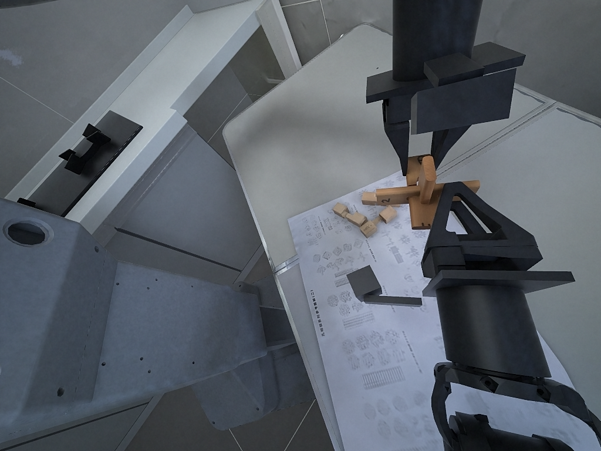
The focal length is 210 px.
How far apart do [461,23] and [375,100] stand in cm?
6.5

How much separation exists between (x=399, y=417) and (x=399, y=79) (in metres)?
0.398

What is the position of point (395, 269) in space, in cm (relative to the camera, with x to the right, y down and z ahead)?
(16.3, 7.6, 35.4)

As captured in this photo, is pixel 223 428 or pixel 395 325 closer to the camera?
pixel 395 325

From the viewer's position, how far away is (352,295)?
36.2cm

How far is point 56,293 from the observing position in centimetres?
19.7

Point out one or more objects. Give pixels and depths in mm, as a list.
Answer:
- slotted wooden bar (382, 195): 230 mm
- notched square bar (354, 219): 398 mm
- slotted wood stick (426, 164): 189 mm

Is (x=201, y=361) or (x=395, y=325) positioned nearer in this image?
(x=395, y=325)

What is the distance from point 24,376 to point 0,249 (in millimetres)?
107

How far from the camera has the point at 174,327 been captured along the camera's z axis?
1.149 ft

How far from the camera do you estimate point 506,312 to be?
142 mm

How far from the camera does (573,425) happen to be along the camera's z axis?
22.6 cm

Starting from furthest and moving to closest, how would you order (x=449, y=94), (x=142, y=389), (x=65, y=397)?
(x=142, y=389) > (x=65, y=397) > (x=449, y=94)

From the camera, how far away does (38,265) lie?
0.637ft

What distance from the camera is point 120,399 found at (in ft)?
0.831

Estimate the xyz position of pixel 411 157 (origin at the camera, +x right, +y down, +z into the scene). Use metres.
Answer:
(0.132, -0.081, 0.246)

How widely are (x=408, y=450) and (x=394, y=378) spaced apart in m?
0.075

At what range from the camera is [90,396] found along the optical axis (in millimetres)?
226
